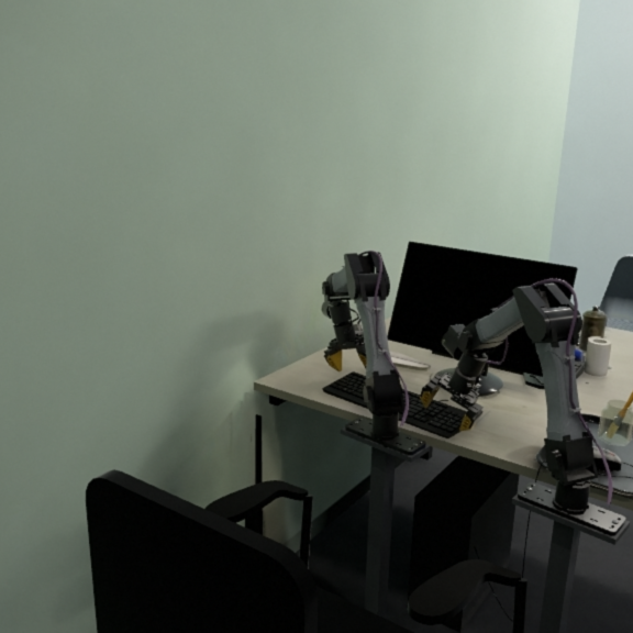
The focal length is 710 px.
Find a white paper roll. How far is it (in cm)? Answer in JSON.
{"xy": [602, 355], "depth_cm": 213.2}
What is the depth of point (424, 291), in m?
2.12
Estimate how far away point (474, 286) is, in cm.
204.1
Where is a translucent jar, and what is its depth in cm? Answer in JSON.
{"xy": [621, 430], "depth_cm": 170.4}
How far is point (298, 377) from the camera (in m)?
2.11
